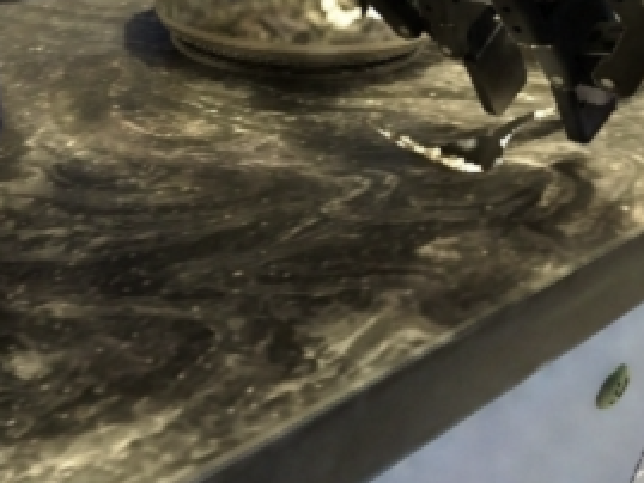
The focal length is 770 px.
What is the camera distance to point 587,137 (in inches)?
12.01

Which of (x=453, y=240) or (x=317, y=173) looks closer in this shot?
(x=453, y=240)

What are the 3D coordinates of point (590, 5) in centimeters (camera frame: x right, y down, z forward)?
(8.4, -7.6, 26.1)

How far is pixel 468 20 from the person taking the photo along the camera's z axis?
0.286 m

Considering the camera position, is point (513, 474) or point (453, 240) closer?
point (453, 240)

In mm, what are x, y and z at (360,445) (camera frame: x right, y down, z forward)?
(9, 52, 204)

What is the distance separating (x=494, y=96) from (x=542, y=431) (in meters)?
0.135

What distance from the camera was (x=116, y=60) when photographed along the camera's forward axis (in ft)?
1.252

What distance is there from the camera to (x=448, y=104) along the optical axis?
0.363m

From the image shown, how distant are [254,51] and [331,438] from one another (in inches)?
8.66

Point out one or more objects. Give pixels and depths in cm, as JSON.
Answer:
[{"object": "silver fork", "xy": [468, 156], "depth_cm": 30.9}]

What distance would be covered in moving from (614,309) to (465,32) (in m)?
0.111

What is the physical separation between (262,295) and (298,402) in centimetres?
4.3

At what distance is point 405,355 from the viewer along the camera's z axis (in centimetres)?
20.5

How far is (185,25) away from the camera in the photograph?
1.214 feet

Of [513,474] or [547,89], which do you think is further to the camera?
[547,89]

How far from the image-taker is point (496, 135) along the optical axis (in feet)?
1.051

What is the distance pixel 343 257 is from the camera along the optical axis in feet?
0.795
